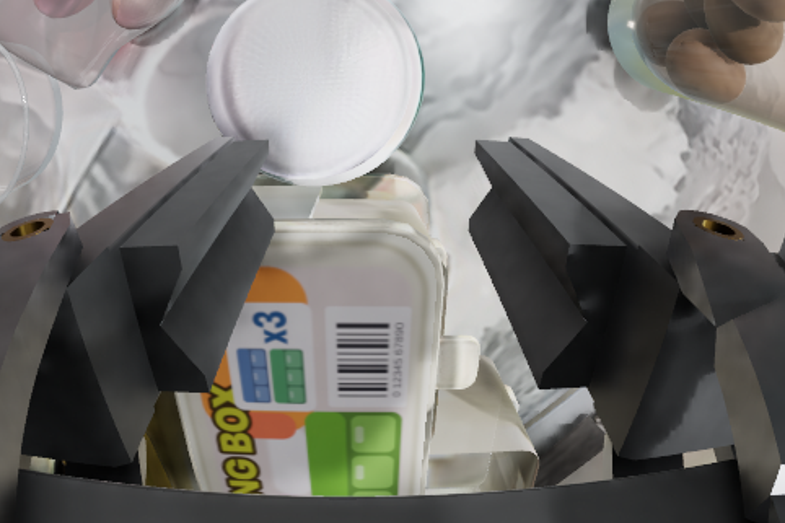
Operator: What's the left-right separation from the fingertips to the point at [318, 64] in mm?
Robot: left 13 mm
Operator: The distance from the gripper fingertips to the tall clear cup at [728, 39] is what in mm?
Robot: about 111 mm
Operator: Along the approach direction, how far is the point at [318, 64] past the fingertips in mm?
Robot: about 23 mm
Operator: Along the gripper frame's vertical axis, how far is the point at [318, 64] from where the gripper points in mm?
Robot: up 25 mm
